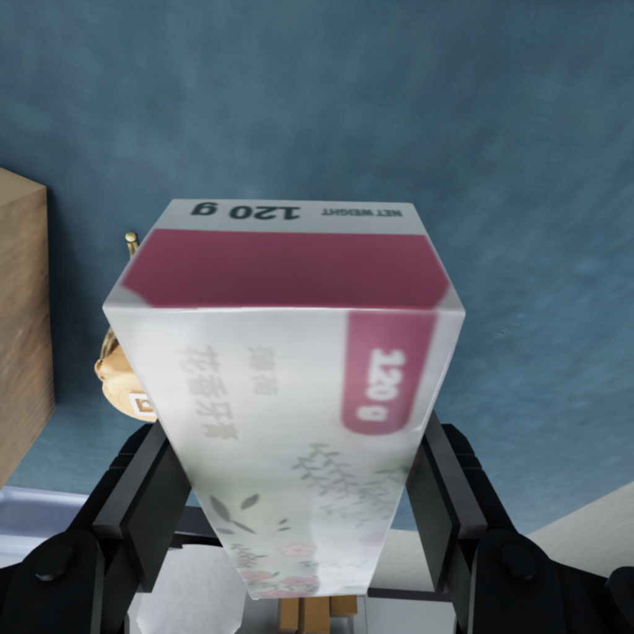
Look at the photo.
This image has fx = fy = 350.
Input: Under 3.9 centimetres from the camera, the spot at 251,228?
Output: No
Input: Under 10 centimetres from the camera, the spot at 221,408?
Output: Yes
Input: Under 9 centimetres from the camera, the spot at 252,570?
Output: No
